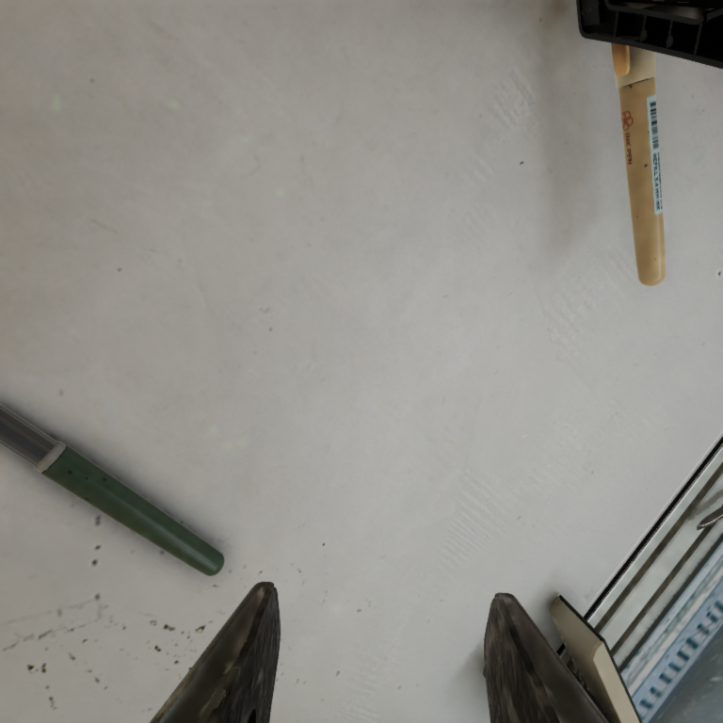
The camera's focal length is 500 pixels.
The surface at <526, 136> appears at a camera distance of 8.6 inches.
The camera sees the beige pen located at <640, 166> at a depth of 7.7 inches.
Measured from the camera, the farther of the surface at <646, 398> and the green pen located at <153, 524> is the surface at <646, 398>.
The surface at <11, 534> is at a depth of 7.3 inches.
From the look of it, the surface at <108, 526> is 7.7 inches from the camera.
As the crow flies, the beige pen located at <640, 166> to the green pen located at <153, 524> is 9.2 inches.
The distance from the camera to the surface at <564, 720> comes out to 2.5 inches.
